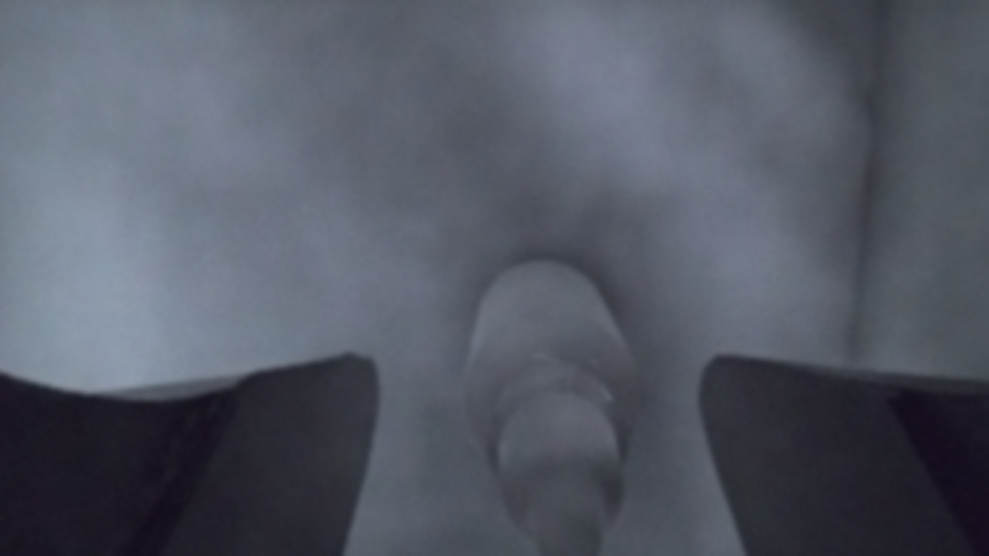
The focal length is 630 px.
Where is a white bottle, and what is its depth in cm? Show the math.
Pixel: (524, 305)
Opposite edges: (466, 367), (624, 347)
Apparent size = √((624 − 466)² + (367 − 347)²) = 159 px
True size ≈ 2.6 cm
Distance = focal length × true size / apparent size = 630 × 2.6 / 159 = 10.3 cm
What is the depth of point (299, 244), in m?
0.149
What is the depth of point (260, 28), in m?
0.143
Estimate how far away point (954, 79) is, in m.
0.119
